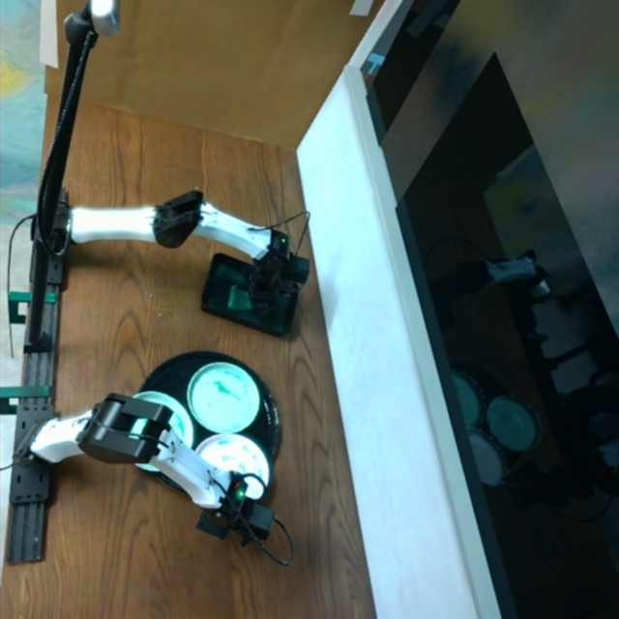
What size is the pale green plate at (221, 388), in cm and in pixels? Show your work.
Actual span ≈ 18.0 cm
Opposite edges: (223, 362), (223, 433)
Span in pixels = 433 − 362 = 71 px
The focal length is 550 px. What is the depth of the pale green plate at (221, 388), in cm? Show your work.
Depth = focal length × actual span / span in pixels = 550 × 18.0 / 71 = 139.4 cm
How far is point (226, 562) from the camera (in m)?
1.219
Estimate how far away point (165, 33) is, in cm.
148.8
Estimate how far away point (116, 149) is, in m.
1.612
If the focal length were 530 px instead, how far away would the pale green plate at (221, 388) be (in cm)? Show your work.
Depth = focal length × actual span / span in pixels = 530 × 18.0 / 71 = 134.4 cm
